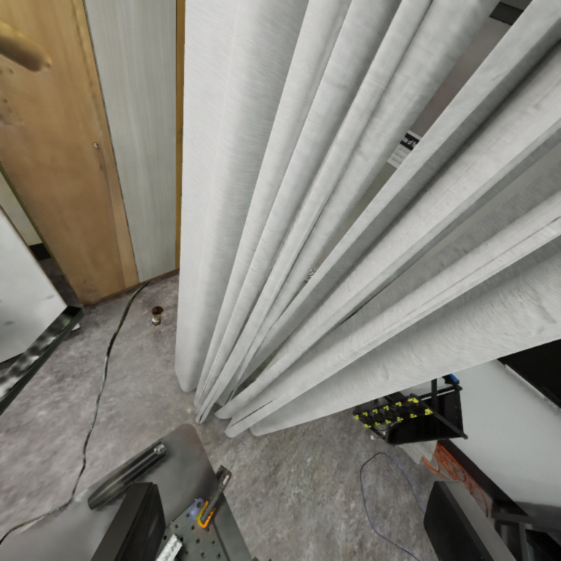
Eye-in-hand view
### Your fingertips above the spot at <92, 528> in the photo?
yes

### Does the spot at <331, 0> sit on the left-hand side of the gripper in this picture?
no

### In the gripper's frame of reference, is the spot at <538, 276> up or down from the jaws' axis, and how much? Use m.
0.028 metres up

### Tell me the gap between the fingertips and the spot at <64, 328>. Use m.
about 0.419 metres

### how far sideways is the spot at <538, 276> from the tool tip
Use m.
0.288 metres right

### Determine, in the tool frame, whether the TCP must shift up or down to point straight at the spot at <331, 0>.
up

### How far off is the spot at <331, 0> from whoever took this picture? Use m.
about 0.199 metres

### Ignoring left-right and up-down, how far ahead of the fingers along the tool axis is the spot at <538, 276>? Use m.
about 0.174 metres

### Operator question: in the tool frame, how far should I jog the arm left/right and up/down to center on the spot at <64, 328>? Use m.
0.338 metres left and 0.070 metres down

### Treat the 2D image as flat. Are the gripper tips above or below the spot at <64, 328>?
below

